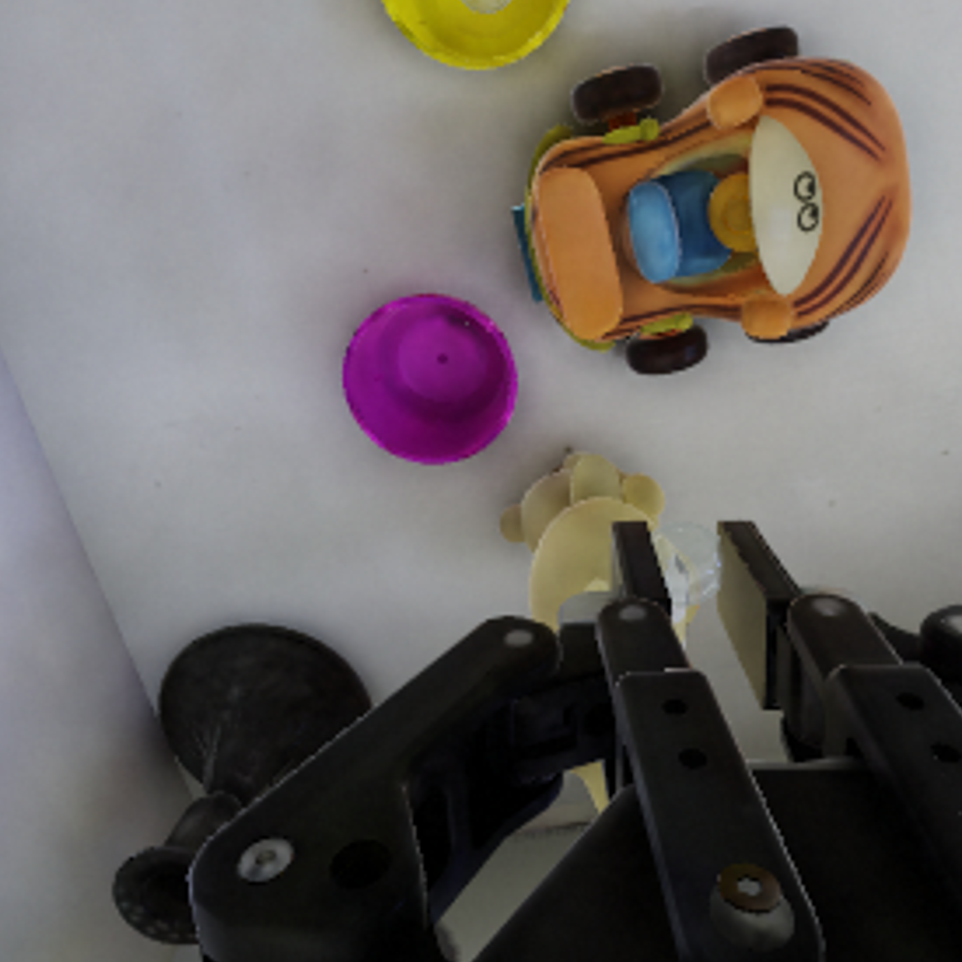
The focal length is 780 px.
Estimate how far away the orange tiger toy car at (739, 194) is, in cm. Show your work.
Physical size ~ 11.6 cm
Edge pixels: (521, 249), (905, 153)
Size in pixels = sqrt((905 - 521)**2 + (249 - 153)**2) = 396 px
Depth = focal length * physical size / size in pixels = 780 * 11.6 / 396 = 22.8 cm
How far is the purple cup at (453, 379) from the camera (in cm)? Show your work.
Physical size ~ 6.1 cm
Edge pixels: (343, 379), (517, 379)
Size in pixels = 517 - 343 = 174 px
Depth = focal length * physical size / size in pixels = 780 * 6.1 / 174 = 27.3 cm
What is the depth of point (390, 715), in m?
0.101
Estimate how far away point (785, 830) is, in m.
0.083
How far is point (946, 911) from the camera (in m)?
0.072
